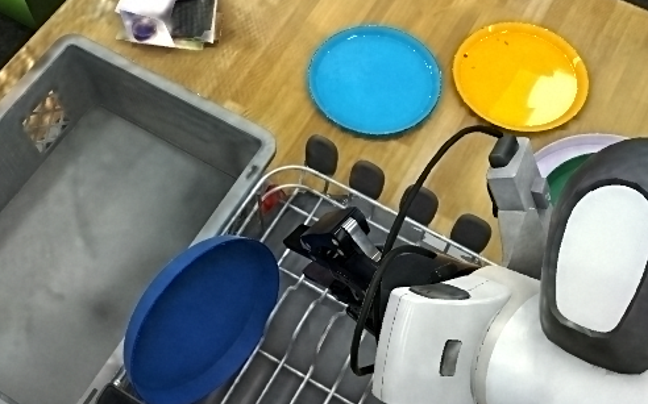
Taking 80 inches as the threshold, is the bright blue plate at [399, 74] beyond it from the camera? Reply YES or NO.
NO.
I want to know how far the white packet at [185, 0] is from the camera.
41.5 inches.
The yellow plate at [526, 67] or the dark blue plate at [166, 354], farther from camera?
The yellow plate.
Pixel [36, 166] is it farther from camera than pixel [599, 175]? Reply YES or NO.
YES.
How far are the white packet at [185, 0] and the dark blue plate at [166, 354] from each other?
21.4 inches.
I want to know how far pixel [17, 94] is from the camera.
33.6 inches.
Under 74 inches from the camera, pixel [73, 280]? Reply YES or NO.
YES.
